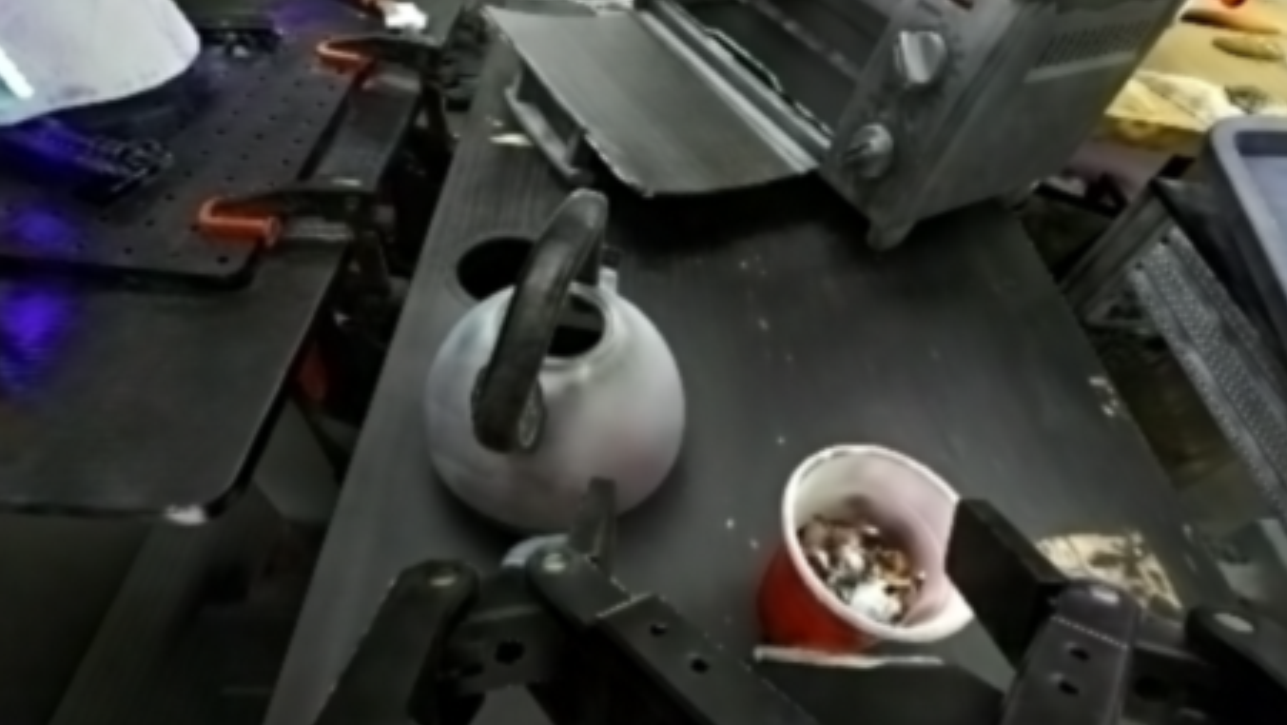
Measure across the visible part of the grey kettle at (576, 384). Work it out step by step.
Physical span ≈ 12.5 cm
Edges: (468, 507), (641, 311)
Span in the image = sqrt((641 - 468)^2 + (507 - 311)^2) = 261 px
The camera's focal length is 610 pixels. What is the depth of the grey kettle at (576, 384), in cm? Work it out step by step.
Distance from the camera = focal length * physical span / span in the image = 610 * 12.5 / 261 = 29.2 cm
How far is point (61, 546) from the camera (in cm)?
97.5
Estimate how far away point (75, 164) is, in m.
0.37
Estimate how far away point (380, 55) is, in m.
0.50
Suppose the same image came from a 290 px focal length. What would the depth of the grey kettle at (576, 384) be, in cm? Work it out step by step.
Distance from the camera = focal length * physical span / span in the image = 290 * 12.5 / 261 = 13.9 cm
